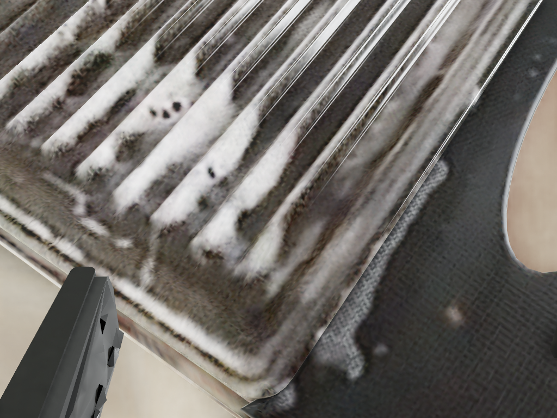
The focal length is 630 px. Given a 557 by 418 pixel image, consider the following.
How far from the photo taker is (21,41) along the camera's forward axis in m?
0.16

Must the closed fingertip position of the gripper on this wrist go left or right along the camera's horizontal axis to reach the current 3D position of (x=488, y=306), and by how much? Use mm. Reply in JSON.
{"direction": "right", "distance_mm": 31}

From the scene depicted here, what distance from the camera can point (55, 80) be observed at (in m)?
0.15

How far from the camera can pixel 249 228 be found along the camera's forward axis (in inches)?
5.45

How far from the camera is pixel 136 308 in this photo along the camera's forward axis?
124mm

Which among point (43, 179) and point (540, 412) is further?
point (43, 179)

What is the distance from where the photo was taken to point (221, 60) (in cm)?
16.1

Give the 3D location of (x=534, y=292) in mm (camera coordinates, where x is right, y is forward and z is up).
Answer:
(51, 126, -17)

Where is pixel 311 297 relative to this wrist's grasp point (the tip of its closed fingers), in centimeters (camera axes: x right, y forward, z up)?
(-0.4, 2.5, -0.2)

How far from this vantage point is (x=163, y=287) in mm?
127

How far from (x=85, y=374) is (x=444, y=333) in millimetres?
70

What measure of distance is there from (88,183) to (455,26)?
10.0 cm

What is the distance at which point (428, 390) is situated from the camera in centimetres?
11.7

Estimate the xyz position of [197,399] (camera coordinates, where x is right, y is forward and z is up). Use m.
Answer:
(-0.022, 0.171, -0.051)

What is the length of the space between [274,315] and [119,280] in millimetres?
32

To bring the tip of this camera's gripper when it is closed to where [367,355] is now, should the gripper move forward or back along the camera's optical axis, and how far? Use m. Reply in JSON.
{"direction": "forward", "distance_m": 0.021}

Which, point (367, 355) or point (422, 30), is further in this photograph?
point (422, 30)

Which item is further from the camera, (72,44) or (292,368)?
(72,44)

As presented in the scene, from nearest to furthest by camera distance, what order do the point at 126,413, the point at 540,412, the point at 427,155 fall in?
1. the point at 540,412
2. the point at 427,155
3. the point at 126,413

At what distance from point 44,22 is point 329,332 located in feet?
0.37

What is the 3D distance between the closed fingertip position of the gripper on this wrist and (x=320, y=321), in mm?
23

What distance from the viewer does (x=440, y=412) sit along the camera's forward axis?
115 mm

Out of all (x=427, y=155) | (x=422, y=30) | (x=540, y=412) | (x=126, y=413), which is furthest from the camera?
(x=126, y=413)

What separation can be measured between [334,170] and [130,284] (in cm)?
5.2

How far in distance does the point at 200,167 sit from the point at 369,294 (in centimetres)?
4.7

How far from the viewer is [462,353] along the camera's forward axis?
0.12 meters

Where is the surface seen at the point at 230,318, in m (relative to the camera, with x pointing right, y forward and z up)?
(-0.010, 0.125, -0.022)
